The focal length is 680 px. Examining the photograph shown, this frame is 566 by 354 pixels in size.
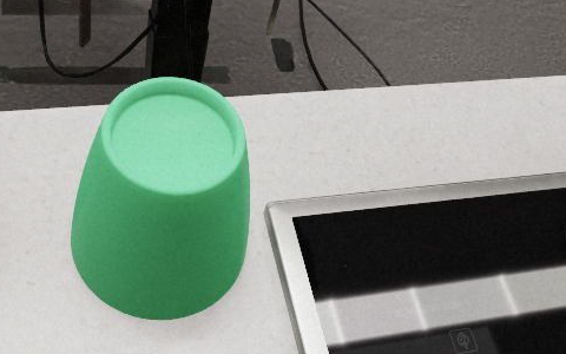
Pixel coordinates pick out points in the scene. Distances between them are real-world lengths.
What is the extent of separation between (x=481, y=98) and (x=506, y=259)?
104mm

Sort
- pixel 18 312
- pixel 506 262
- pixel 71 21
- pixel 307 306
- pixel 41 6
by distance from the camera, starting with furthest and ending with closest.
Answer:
1. pixel 71 21
2. pixel 41 6
3. pixel 506 262
4. pixel 307 306
5. pixel 18 312

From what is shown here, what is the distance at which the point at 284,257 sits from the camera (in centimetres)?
30.2

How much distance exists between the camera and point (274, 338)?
288mm

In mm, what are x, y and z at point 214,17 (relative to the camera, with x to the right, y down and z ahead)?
(-162, -371, 1608)

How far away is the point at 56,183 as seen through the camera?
0.304 metres

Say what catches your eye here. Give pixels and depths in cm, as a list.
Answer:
- green cup (156, 174): 23.3 cm

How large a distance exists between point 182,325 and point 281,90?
127.5 centimetres

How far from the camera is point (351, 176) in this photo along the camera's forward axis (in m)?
0.343

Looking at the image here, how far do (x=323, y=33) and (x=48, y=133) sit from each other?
1.390 m

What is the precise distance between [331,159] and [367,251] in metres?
0.055

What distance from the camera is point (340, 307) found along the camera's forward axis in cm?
29.5

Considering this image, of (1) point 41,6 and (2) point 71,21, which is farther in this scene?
(2) point 71,21

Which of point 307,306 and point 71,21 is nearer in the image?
point 307,306

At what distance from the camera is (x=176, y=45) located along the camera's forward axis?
0.963m

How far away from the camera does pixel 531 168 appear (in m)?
0.371

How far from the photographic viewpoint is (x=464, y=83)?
1.296 feet

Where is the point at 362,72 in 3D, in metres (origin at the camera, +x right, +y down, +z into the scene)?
(0.182, -0.240, 1.613)
